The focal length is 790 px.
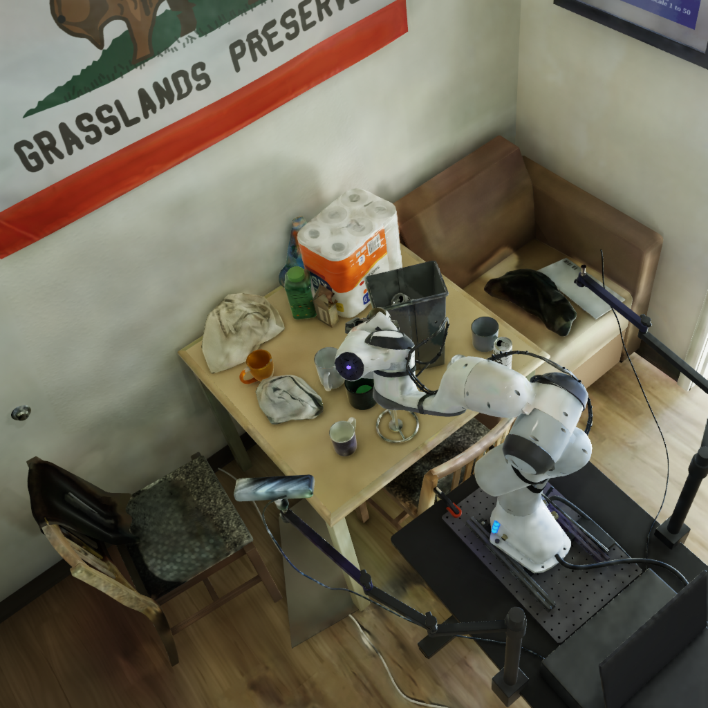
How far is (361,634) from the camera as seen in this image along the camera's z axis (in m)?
2.862

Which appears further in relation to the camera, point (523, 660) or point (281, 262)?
point (281, 262)

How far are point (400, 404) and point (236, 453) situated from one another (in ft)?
5.130

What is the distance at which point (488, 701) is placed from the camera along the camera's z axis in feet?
8.759

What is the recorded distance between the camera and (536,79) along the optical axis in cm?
302.2

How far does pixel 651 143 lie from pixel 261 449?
1940 mm

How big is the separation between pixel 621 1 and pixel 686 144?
1.651ft

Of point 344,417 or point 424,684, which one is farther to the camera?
point 424,684

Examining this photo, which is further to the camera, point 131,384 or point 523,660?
point 131,384

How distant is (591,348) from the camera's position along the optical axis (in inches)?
121.32

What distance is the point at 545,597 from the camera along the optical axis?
2.048 m

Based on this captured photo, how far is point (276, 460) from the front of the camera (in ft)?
8.039

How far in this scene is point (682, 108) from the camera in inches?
100.43

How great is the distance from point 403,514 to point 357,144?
1.337m

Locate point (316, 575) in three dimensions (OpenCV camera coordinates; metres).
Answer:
(-0.143, 0.840, 3.013)

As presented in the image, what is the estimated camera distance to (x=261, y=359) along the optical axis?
8.679ft

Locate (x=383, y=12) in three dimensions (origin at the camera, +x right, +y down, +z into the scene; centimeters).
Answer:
(9.2, -107.1, 249.1)

